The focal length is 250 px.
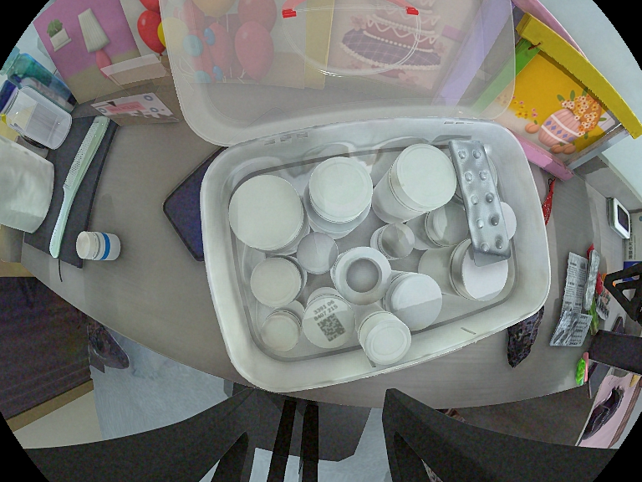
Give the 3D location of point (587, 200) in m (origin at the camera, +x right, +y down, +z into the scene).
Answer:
(0.417, -0.063, 0.228)

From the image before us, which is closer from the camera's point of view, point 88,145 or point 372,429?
point 88,145

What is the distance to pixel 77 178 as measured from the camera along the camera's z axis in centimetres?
20.6

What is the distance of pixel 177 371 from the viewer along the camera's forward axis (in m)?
1.127

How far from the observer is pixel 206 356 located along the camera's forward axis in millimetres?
207

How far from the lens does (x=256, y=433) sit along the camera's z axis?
2.41 inches

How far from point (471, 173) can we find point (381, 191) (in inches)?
2.62

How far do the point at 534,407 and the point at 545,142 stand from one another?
678 mm

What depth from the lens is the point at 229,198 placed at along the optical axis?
156 millimetres

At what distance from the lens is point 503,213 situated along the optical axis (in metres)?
0.139

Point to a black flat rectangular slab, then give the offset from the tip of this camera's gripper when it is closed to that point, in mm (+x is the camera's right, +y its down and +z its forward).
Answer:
[82,126], offset (-347, -219, 149)

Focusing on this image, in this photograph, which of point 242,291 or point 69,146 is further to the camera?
point 69,146

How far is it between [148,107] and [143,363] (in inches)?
61.80

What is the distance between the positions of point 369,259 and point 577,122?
0.291m

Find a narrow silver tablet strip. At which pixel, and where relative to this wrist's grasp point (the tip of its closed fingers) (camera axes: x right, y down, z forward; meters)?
(491, 248), offset (0.109, -0.049, 0.067)

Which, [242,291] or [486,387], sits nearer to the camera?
[242,291]

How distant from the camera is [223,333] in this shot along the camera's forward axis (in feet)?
0.384

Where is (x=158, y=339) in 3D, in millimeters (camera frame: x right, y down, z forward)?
(-168, 102, 207)

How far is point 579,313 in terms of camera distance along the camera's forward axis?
0.652ft
